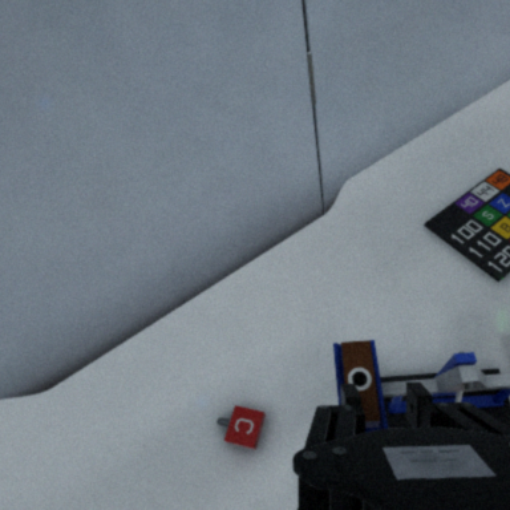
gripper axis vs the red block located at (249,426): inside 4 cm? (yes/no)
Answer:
No
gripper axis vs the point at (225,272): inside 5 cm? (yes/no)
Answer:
No
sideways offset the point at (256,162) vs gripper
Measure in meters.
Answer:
left 0.075
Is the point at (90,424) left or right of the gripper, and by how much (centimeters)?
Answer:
left 20.8
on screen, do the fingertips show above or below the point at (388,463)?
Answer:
Above
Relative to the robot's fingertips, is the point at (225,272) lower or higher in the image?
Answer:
Higher
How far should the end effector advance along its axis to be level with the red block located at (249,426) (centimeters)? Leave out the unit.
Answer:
9.7
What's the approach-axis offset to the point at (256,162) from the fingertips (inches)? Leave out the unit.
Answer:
6.5
